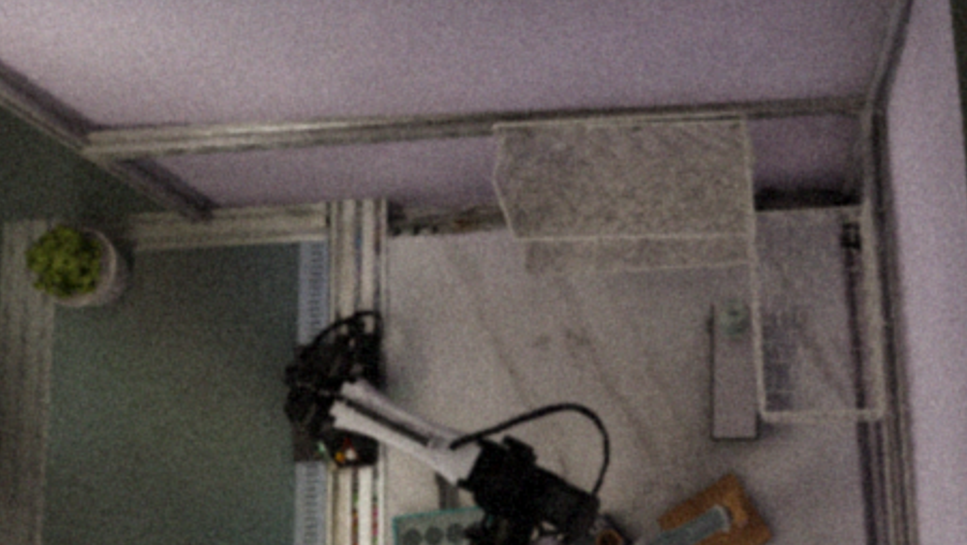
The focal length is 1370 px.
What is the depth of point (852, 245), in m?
2.159
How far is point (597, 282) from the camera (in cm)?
208.7
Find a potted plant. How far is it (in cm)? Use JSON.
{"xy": [78, 269], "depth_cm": 200.4}
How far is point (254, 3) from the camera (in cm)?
139.6
